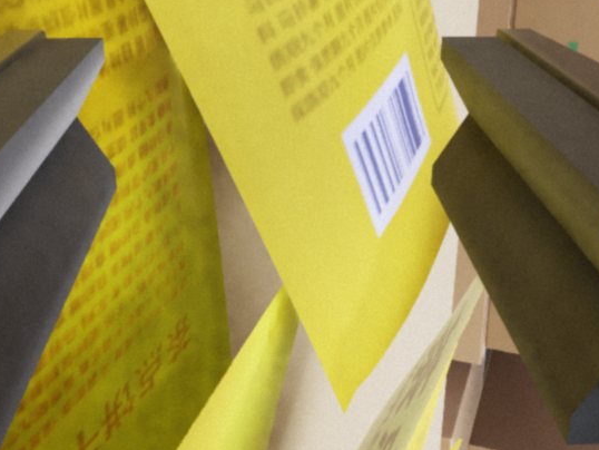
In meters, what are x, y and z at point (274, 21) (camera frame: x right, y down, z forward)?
(-0.004, -0.035, 0.138)

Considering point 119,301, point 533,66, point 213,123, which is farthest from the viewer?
point 119,301

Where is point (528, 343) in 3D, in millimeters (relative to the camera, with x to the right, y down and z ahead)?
(21, 11, 72)

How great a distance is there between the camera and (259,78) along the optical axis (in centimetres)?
13.6

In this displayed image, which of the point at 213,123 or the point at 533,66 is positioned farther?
the point at 213,123

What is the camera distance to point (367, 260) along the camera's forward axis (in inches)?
6.29

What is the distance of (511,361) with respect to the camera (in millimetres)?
1249

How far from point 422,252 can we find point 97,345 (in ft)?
0.24

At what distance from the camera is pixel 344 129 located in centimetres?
15.4

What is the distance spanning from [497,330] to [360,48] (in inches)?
33.94

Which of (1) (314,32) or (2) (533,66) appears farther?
(1) (314,32)

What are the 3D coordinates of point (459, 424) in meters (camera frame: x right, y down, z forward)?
(0.238, 0.298, 1.195)

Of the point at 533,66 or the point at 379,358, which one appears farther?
the point at 379,358

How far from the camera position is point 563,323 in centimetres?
6.8

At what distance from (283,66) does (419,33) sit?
6.7cm

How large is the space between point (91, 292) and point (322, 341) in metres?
0.04

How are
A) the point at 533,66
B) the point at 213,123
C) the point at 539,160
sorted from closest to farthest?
1. the point at 539,160
2. the point at 533,66
3. the point at 213,123

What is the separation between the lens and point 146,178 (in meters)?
0.16

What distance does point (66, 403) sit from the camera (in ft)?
0.48

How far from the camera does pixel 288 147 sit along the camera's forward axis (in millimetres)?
141

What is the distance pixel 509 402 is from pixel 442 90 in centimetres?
103.9

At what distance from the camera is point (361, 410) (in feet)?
1.48
